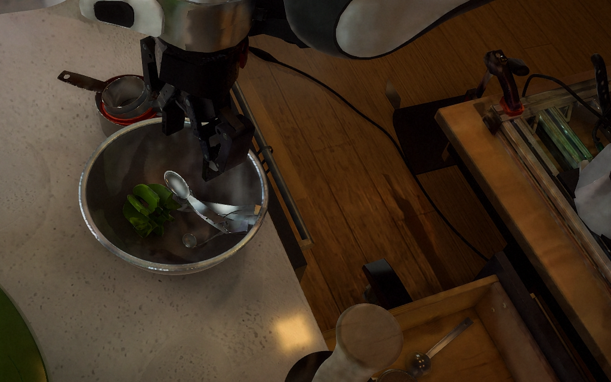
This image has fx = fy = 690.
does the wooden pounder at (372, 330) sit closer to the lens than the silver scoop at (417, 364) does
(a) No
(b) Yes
b
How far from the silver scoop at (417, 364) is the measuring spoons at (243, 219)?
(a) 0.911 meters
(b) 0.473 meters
b
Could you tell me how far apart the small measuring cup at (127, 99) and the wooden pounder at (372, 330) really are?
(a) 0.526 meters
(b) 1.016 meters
a
